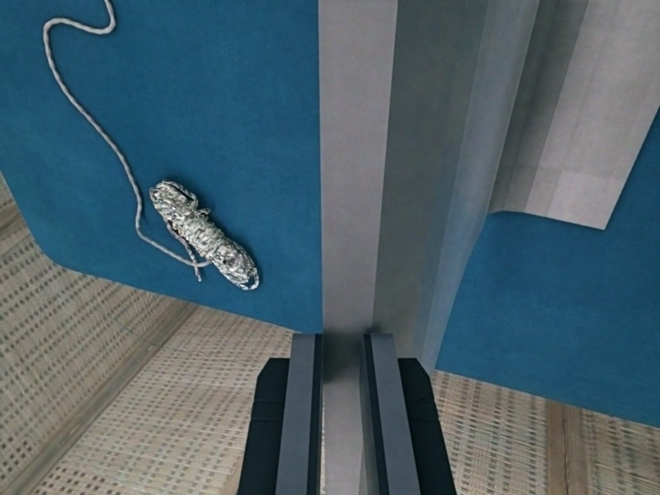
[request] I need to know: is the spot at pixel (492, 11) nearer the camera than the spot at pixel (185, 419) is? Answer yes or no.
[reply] Yes
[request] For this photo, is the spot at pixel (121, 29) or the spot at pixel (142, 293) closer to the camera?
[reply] The spot at pixel (121, 29) is closer to the camera.
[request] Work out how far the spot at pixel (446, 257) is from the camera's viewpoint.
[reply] I'd say 14.9 centimeters.
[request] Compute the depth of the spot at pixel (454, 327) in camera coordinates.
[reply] Maybe 54.8 centimeters.
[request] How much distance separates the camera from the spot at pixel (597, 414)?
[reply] The spot at pixel (597, 414) sits about 85.3 centimeters away.
